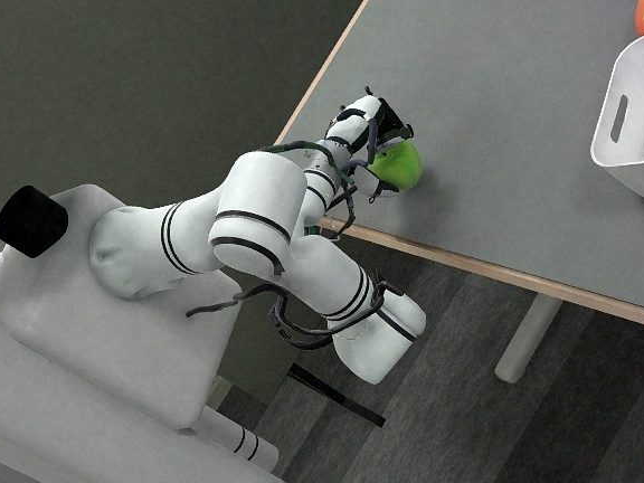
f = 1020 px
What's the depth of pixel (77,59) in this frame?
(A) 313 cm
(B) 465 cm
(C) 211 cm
C
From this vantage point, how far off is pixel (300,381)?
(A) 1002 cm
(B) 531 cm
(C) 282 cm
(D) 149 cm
C
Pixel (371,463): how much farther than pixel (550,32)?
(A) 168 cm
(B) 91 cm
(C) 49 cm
B
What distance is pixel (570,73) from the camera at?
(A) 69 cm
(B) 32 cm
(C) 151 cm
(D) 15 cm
C
